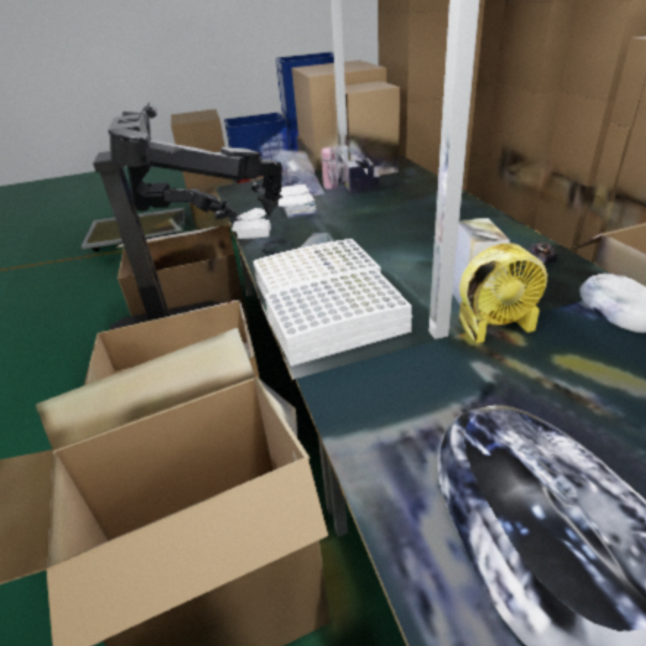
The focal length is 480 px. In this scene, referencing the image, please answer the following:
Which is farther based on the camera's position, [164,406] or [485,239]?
[485,239]

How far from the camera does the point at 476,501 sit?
92.1 cm

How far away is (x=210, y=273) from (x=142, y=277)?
0.537 metres

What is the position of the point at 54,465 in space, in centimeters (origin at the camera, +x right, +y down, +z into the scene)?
(-63.6, 33.6, 113.8)

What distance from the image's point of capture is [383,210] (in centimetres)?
234.2

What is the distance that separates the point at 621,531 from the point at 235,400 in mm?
932

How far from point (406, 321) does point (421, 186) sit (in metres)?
1.342

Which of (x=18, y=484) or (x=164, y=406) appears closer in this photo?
(x=18, y=484)

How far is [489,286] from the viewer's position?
1.386 metres

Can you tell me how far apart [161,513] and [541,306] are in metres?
1.361

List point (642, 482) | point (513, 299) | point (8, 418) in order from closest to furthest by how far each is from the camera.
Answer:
point (642, 482) → point (513, 299) → point (8, 418)

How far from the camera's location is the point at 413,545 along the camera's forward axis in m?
0.938

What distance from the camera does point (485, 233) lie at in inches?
57.31

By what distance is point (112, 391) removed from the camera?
1.320 m

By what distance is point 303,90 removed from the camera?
9.294 feet

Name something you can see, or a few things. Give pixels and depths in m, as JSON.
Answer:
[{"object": "open cardboard box", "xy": [151, 459], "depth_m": 1.313}, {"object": "yellow desk fan", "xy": [479, 279], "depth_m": 1.329}, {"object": "tan carton", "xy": [364, 126], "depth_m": 2.595}]

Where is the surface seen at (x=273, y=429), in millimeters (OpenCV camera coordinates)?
(-137, 293, 1315)

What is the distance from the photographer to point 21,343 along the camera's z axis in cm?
294.3
